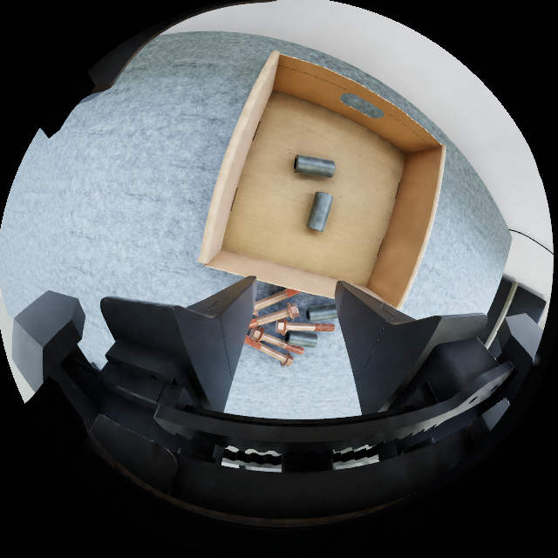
Q: The distance from the gripper fingertips to the dark grey sleeve at pixel 318,316 is what?
[A] 10.8 cm [B] 4.1 cm [C] 6.6 cm
A: A
Q: How far is the spot at 94,350 displaced sideways from the gripper fingers?
[A] right: 32.5 cm [B] left: 32.5 cm
A: B
Q: In the camera on the hand, the copper bolt at pixel 289,312 is how much up or down from the gripper center line?
[A] down: 6.5 cm [B] up: 6.5 cm
A: A
Q: How much space is there between your fingertips and the spot at 68,235?
[A] 30.4 cm [B] 21.4 cm
A: A
Q: How far must the fingertips go to be at the spot at 433,256?
[A] 24.9 cm [B] 35.9 cm
A: A
Q: How far forward is the copper bolt at pixel 289,312, measured from the fingertips along where the gripper points?
[A] 3.3 cm [B] 12.9 cm [C] 6.5 cm [D] 1.7 cm
A: C
